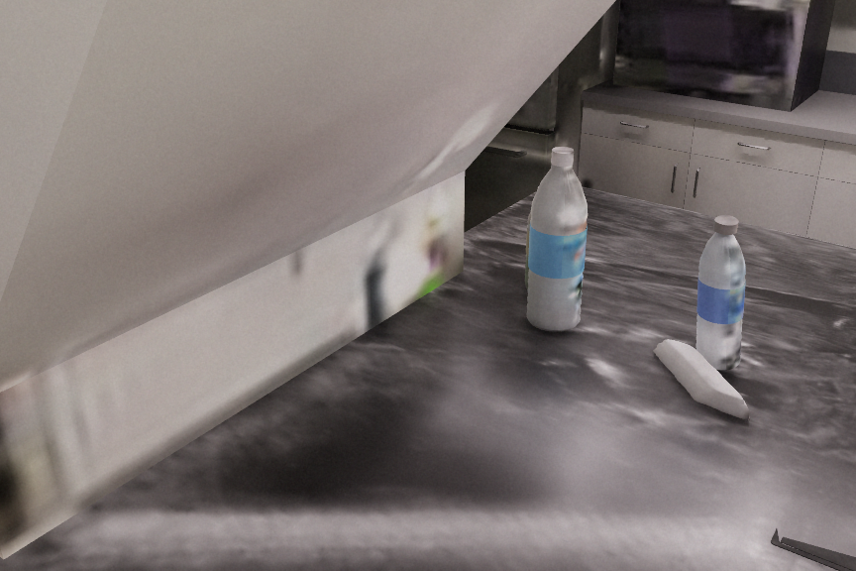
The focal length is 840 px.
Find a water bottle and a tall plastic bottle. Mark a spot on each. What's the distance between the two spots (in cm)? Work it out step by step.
Water bottle: pixel (716, 257), depth ≈ 108.3 cm
Tall plastic bottle: pixel (546, 233), depth ≈ 116.3 cm
Difference across the image ≈ 21.3 cm
Depth difference = 116.3 - 108.3 = 8.0 cm
Total distance = sqrt(difference across the image^2 + depth difference^2) = sqrt(21.3^2 + 8.0^2) = 22.8 cm
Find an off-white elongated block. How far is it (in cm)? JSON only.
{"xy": [708, 393], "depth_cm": 105.6}
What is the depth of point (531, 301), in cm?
123.1
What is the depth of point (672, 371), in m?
1.13
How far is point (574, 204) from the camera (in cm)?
114.6
